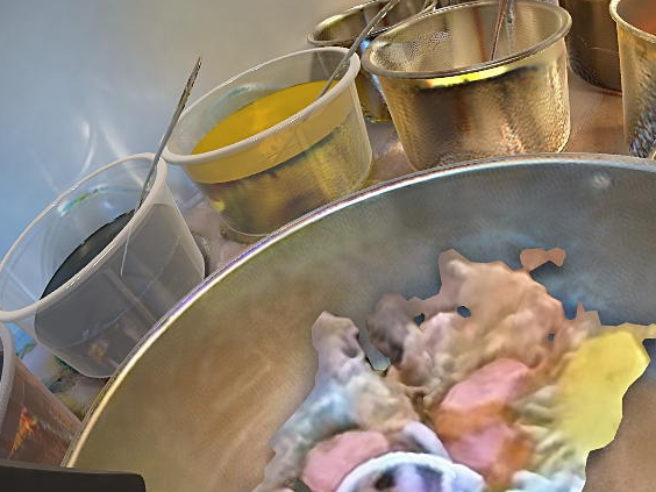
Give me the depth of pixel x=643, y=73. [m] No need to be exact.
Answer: Its depth is about 0.22 m.
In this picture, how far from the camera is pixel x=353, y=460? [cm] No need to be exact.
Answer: 20 cm, roughly.
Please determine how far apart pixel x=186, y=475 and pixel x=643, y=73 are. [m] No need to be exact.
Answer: Straight line: 0.32 m.
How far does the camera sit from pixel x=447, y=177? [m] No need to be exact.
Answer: Pixel x=447, y=177 sits about 0.22 m away.
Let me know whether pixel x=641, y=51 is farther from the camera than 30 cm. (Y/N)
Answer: N
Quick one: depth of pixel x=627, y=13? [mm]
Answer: Roughly 261 mm.
